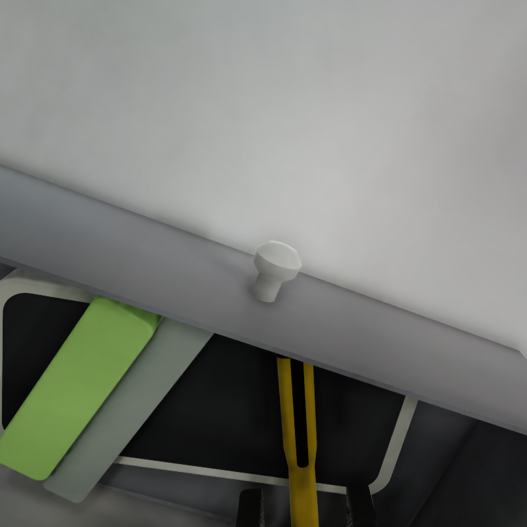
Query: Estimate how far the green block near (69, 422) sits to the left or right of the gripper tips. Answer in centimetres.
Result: 8.2 left
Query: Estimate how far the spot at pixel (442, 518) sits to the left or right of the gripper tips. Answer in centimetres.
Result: 6.1 right
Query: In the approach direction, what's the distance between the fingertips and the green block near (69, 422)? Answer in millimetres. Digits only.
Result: 6
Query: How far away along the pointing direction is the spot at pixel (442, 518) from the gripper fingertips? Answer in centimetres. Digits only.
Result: 3.1
